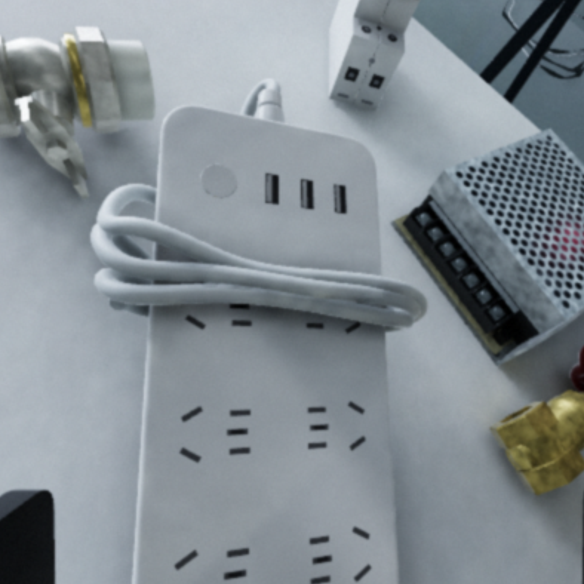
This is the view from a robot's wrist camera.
Where's the silver metal pipe fitting at (117, 77) relative to the claw, left or right?
Left
How much farther forward along the gripper's pointing direction is the silver metal pipe fitting at (117, 77) than the fingertips? Give it in centimetres.
12.3 cm
Is the closest approach of the TCP's axis to the brass valve at (553, 432) within 5 cm? Reply YES or NO.
NO
